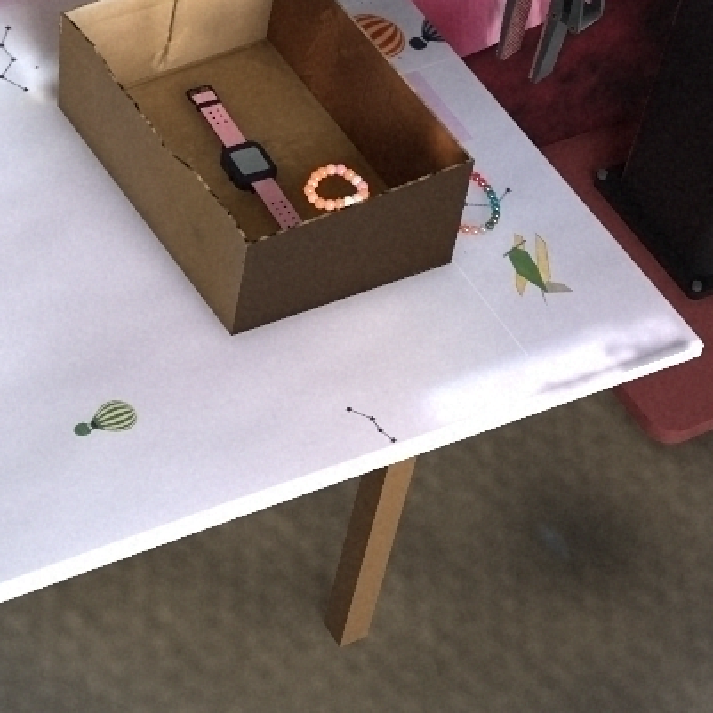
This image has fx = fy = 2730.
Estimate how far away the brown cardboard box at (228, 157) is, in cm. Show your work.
Actual size ~ 25.1 cm
Endpoints: (144, 222), (376, 46)
Apparent size = sqrt((376 - 144)**2 + (222 - 46)**2) = 291 px
Depth = focal length * actual size / apparent size = 2730 * 25.1 / 291 = 235.5 cm
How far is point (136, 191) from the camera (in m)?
2.291
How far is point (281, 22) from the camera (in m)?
2.450
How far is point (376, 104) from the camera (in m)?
2.354
